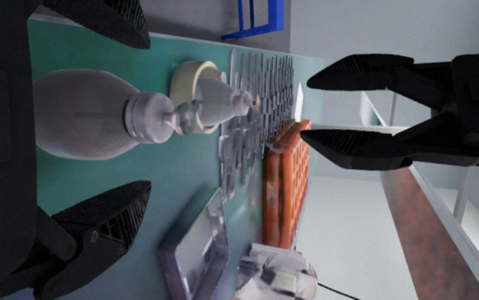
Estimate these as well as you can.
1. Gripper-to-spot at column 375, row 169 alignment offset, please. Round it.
Right: 18 cm, down: 5 cm.
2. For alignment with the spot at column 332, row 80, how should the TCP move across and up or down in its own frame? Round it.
Right: 14 cm, up: 4 cm.
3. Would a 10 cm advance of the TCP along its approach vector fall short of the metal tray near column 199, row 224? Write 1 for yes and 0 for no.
1
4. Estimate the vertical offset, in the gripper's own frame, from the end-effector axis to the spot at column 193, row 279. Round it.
Down: 25 cm.
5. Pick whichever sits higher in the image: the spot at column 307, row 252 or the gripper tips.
The gripper tips.
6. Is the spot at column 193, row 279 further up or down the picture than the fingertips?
Down.
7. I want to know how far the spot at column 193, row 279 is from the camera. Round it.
About 43 cm.
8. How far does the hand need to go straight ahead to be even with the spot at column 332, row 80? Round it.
About 11 cm.
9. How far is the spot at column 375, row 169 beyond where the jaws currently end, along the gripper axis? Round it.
About 6 cm.
